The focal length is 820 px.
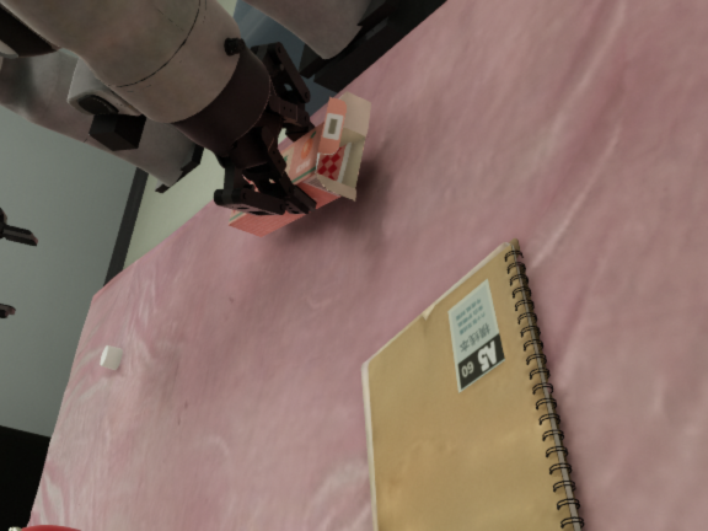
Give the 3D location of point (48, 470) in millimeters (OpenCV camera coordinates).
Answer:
(-514, 344, 1352)

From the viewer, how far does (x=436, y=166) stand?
58.0 cm

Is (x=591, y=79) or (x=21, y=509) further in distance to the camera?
(x=21, y=509)

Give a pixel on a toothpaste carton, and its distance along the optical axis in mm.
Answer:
(342, 118), 592 mm

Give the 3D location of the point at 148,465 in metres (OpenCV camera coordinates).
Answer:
(-0.233, 0.226, 0.915)

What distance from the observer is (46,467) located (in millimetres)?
1379

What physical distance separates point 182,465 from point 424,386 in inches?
16.31

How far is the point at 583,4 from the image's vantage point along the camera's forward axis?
49.4cm

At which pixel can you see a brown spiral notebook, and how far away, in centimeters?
[432,467], 46.2 centimeters

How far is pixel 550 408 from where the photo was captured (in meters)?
0.41

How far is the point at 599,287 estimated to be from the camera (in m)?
0.41

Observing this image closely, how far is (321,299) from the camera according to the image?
670 millimetres

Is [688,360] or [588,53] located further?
[588,53]

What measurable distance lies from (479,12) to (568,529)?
1.244ft

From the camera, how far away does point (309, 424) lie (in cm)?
61.9

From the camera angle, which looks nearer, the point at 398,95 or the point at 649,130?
the point at 649,130

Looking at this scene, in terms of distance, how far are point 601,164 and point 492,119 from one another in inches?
4.65

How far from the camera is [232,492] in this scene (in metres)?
0.70

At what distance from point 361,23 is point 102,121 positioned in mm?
296
